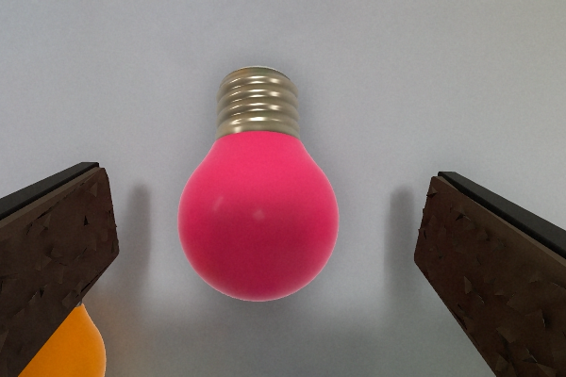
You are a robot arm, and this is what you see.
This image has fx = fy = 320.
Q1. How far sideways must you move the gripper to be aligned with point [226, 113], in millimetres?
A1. 11 millimetres to the left

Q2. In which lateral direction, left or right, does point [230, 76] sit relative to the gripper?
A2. Left

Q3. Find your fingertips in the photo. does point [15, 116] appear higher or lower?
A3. Higher

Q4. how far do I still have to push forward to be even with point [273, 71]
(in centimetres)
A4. 2 centimetres

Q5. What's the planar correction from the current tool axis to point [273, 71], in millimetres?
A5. 1 millimetre to the right, then 35 millimetres up

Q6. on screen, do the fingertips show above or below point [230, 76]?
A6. Below

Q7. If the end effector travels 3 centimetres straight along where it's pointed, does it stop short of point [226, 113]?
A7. No

